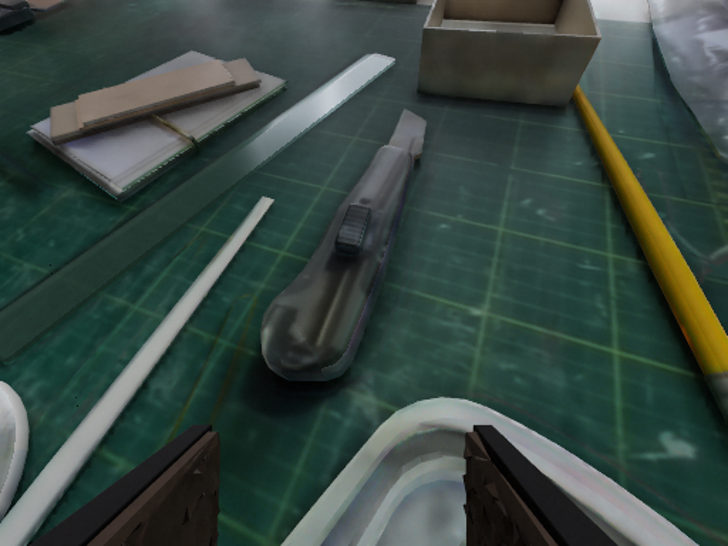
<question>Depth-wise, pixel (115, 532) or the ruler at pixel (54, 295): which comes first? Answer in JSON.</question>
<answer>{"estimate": "pixel (115, 532)"}</answer>
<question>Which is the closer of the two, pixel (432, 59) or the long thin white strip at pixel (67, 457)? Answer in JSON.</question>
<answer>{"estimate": "long thin white strip at pixel (67, 457)"}</answer>
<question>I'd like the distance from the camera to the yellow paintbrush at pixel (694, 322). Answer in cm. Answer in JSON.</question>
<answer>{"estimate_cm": 11.5}</answer>
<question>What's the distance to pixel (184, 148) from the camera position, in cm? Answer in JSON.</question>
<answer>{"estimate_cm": 19.4}</answer>
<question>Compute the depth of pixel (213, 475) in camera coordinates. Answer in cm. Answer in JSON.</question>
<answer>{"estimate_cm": 6.1}</answer>
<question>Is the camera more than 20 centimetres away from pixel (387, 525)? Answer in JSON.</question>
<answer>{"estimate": false}</answer>
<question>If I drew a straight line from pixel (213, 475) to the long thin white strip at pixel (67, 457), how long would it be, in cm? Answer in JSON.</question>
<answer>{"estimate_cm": 9.0}</answer>
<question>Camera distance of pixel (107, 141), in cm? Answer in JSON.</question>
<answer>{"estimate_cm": 20.0}</answer>
